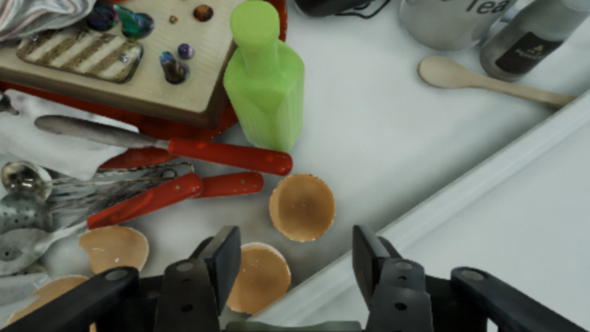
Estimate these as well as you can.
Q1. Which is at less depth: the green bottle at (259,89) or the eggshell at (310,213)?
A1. The green bottle

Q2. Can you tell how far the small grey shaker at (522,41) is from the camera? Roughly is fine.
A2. 21 cm

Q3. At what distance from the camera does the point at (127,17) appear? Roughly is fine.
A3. 19 cm

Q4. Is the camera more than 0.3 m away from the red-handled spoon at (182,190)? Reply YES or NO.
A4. NO

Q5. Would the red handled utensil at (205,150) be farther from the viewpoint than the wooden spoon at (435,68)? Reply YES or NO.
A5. NO

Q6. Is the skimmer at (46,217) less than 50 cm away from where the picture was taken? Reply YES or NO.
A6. YES

